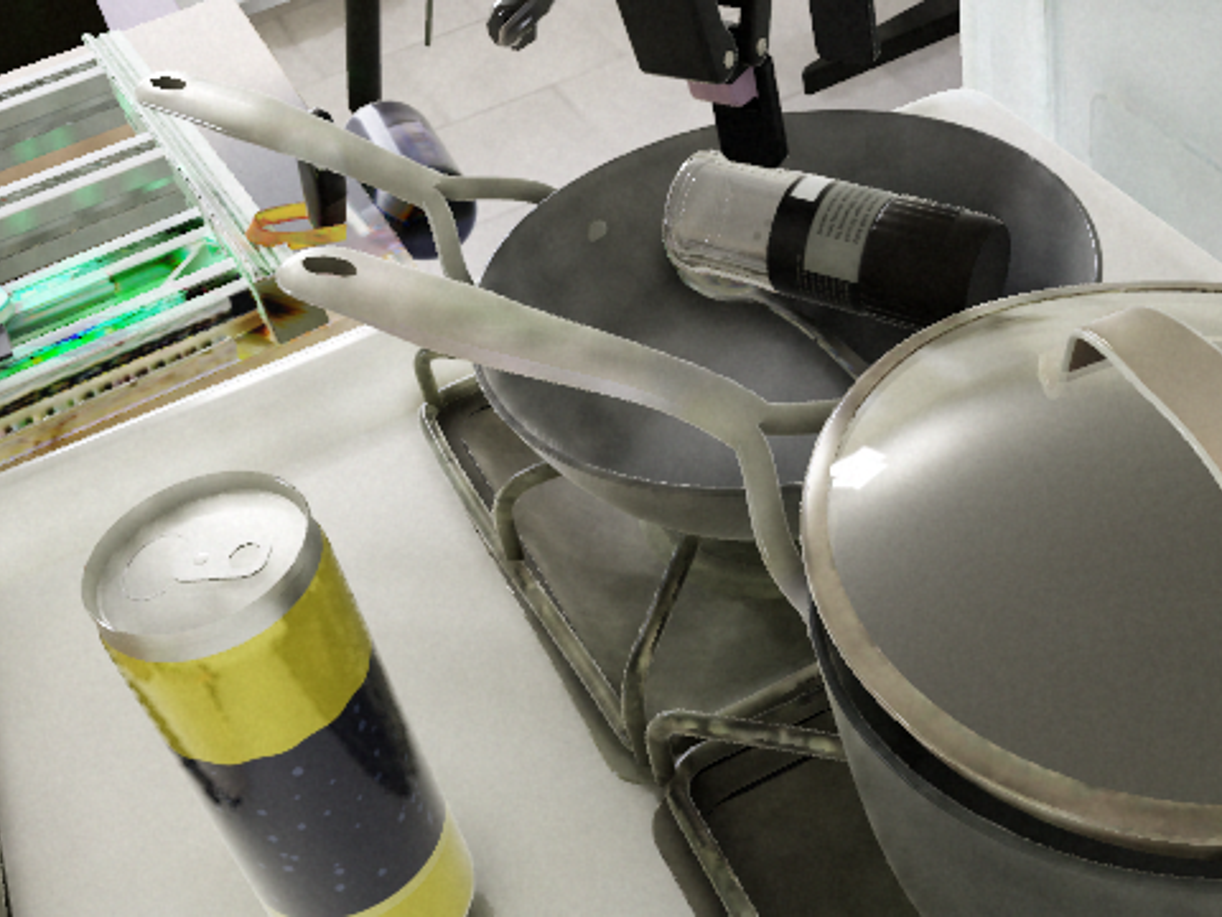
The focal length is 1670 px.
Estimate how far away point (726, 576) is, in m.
0.578
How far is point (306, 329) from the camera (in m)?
1.027
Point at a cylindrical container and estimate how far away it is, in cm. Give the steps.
Position in the image: (724, 238)
Endpoints: (794, 297), (824, 177)
Apparent size = √((824 − 794)² + (297 − 177)²) = 124 px
True size ≈ 4.2 cm
Distance = focal length × true size / apparent size = 1670 × 4.2 / 124 = 56.6 cm
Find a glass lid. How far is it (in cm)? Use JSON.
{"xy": [1220, 666], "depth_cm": 31.6}
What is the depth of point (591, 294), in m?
0.602
